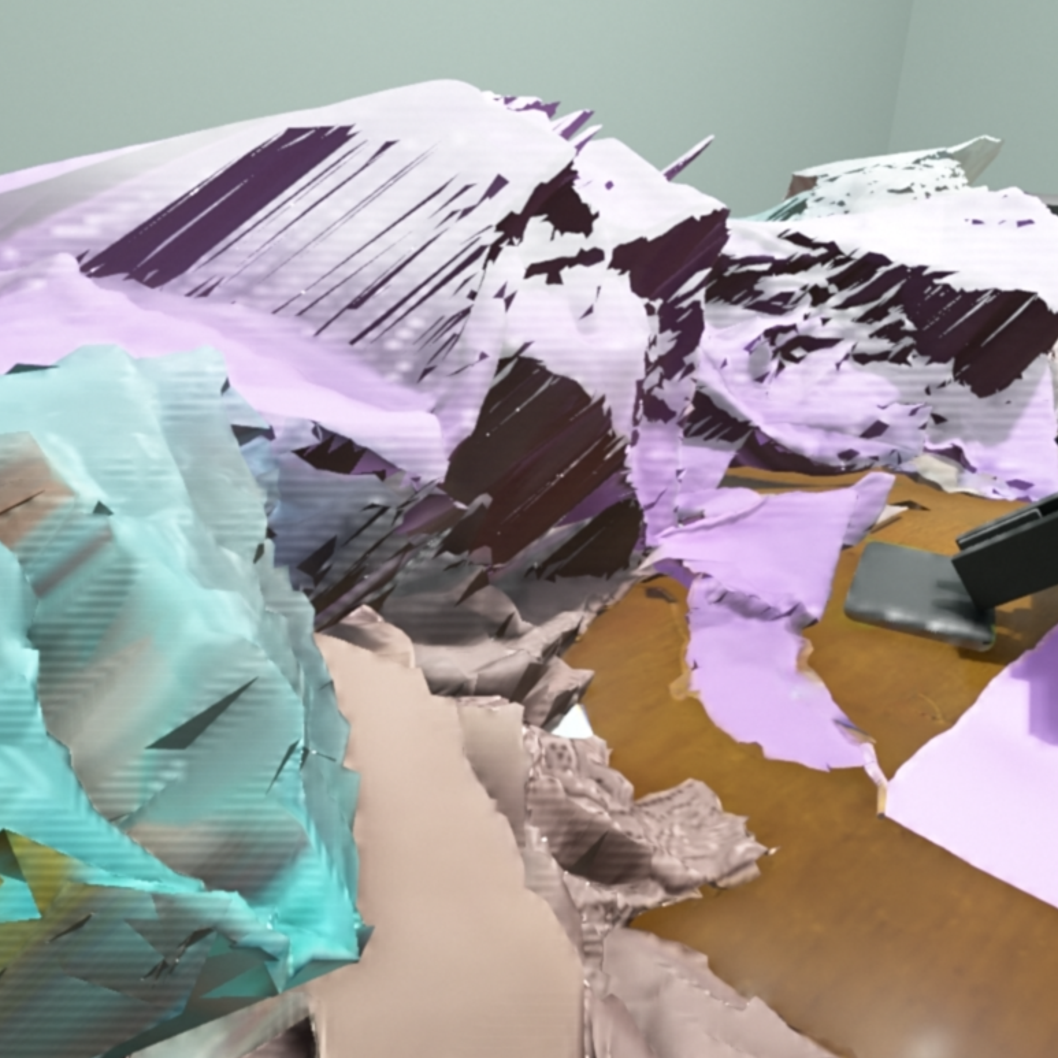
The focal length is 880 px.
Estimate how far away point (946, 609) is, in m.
0.395
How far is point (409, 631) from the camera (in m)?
0.315
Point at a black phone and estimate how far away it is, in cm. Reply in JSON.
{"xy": [934, 583], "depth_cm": 42.0}
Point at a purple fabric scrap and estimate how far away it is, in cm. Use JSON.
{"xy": [746, 585], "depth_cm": 39.3}
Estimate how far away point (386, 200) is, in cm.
26.7
